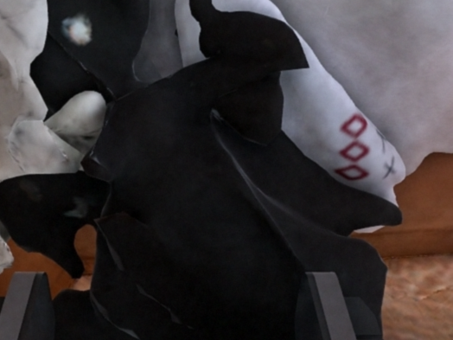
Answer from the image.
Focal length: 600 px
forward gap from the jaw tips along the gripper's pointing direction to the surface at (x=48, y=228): 7.0 cm
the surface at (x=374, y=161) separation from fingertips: 8.3 cm
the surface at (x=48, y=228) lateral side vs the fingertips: left
